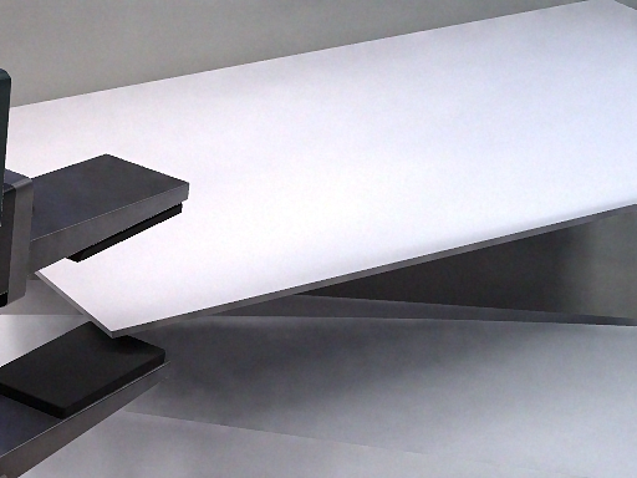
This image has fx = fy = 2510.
How far is it from the point at (276, 310) over to the point at (574, 130)? (Unit: centimetres) Round it. Say it as you would aloud. Answer: ten centimetres
How far is it from the point at (575, 354) over to the point at (66, 311)? (Unit: centimetres) Round it. Say it as you would aloud. Answer: fifteen centimetres
How far is it from the point at (495, 62) over to the point at (179, 257)? (Unit: centimetres) Round it. Say it as you would aloud. Answer: eighteen centimetres
What's the distance to the point at (495, 62) from the camera position? (Unit: centimetres) Round it. Say it as you would aloud. Answer: seventy-eight centimetres
Does the gap between the lens and the point at (179, 257) exceed 30 centimetres? Answer: yes
